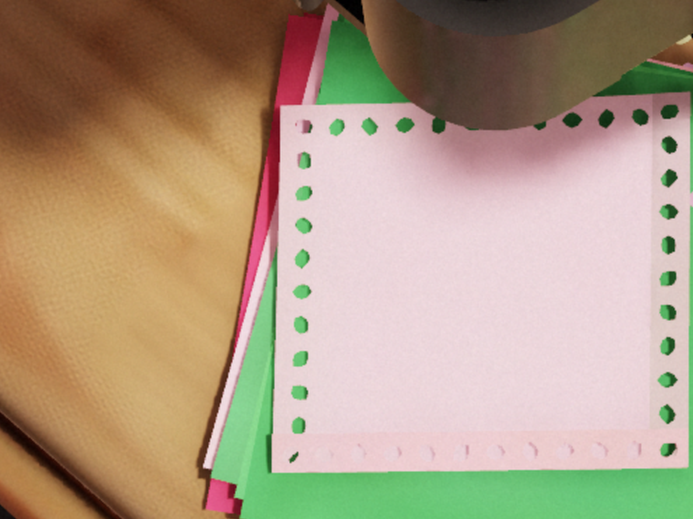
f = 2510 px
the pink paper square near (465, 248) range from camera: 72.9 cm.
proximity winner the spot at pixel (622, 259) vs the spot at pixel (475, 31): The spot at pixel (475, 31).
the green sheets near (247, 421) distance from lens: 72.5 cm.
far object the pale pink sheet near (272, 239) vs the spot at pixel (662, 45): The pale pink sheet near (272, 239).
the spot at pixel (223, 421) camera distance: 72.8 cm.
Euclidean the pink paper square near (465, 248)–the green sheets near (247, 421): 8.1 cm.
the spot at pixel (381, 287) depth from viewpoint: 72.9 cm.
